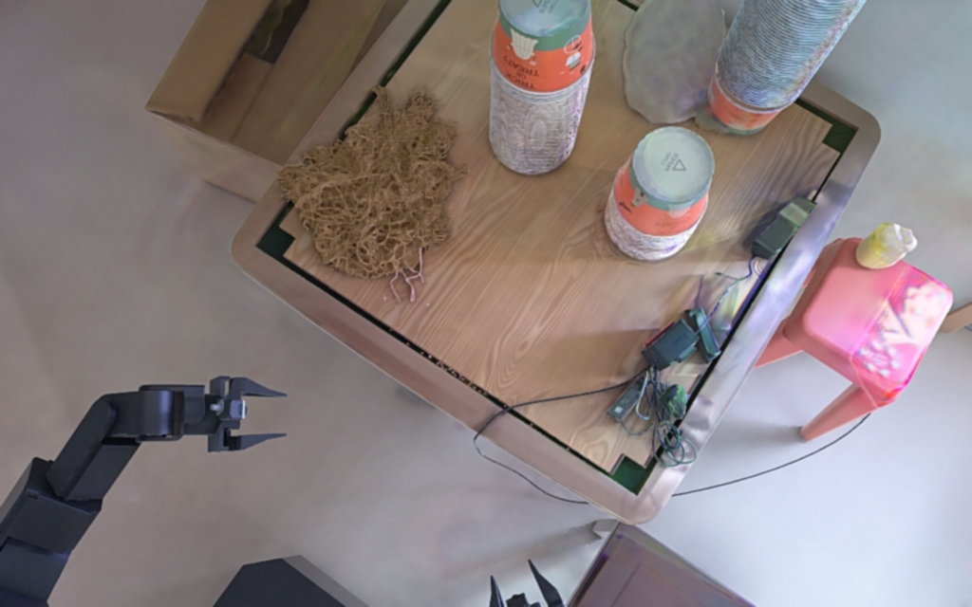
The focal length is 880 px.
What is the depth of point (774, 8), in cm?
131.6
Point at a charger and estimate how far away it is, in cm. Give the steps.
Position in the image: (671, 337)
Opposite edges: (659, 332), (683, 361)
Apparent size = √((683 - 659)² + (361 - 332)²) = 38 px
Physical size ≈ 6.7 cm
Distance from the camera = focal length · physical size / apparent size = 880 · 6.7 / 38 = 155.2 cm
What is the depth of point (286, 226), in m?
1.66
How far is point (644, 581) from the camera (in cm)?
181.1
